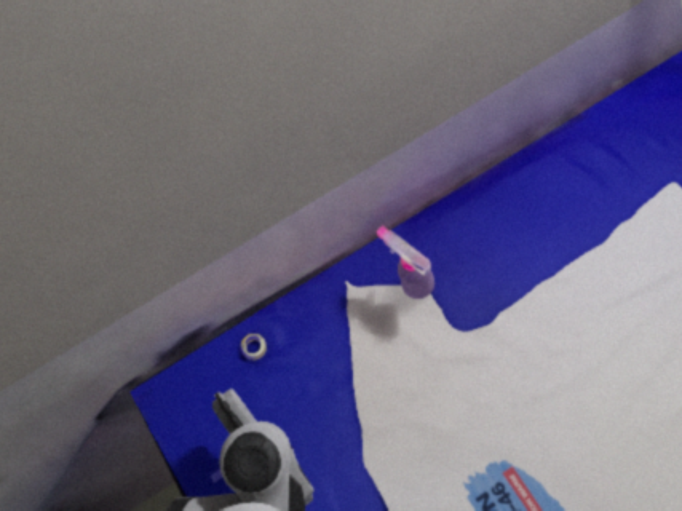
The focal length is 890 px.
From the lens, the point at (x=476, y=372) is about 1.40 metres away.
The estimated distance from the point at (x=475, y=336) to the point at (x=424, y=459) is 0.21 metres.
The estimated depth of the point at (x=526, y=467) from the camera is 1.34 metres.
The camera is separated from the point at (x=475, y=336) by 1.42 metres.
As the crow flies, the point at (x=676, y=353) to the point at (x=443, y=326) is 0.36 metres.
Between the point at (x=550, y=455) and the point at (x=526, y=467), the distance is 0.04 metres.
